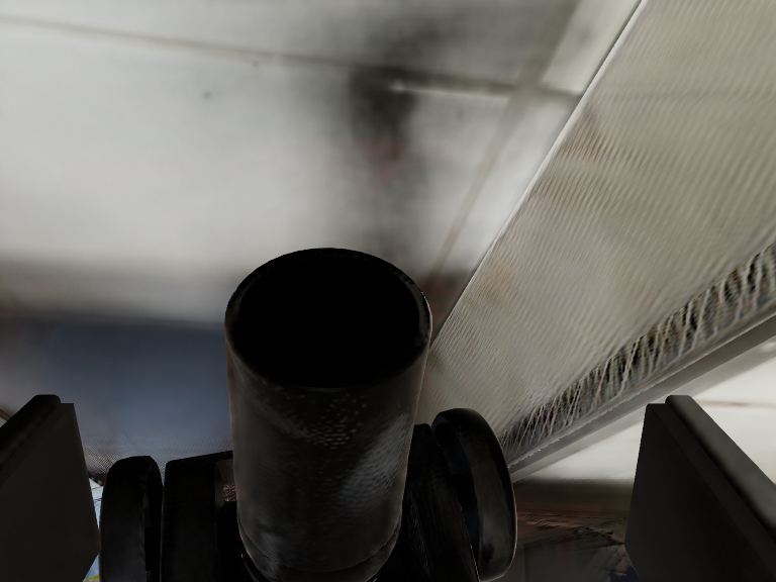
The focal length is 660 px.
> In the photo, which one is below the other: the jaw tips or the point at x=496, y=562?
The point at x=496, y=562
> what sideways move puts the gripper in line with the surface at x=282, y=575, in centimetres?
Left by 1.9 cm
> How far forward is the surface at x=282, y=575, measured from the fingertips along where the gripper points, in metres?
0.022 m
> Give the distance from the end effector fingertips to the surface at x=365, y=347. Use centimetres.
3.8 cm
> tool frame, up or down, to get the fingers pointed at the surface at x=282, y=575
Down
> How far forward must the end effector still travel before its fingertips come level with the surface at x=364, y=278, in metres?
0.032 m
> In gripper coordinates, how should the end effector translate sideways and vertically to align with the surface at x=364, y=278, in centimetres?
Left by 0.1 cm; up by 2.3 cm
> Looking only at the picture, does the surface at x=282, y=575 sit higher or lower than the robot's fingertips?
Lower
